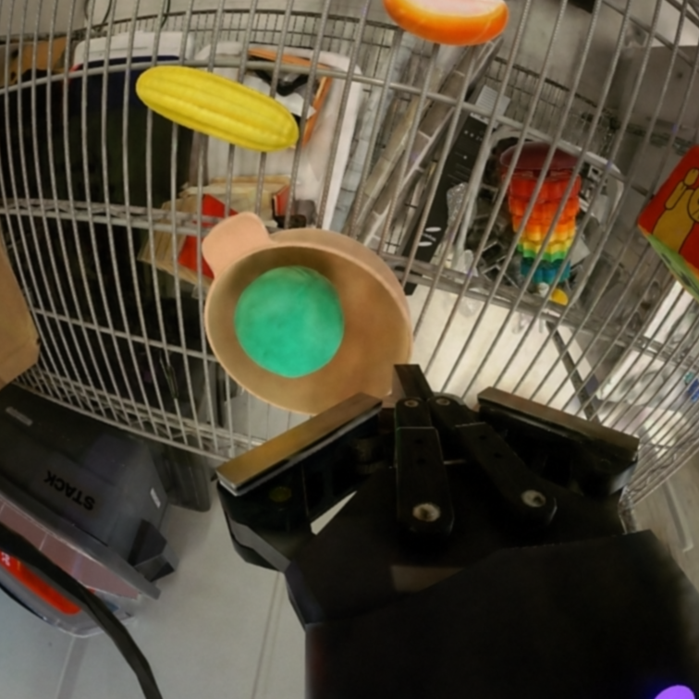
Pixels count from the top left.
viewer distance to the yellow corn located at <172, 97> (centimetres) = 13.7
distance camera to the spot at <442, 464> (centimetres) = 8.5
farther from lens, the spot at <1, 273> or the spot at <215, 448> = spot at <215, 448>
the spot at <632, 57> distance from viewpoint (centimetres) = 48.3
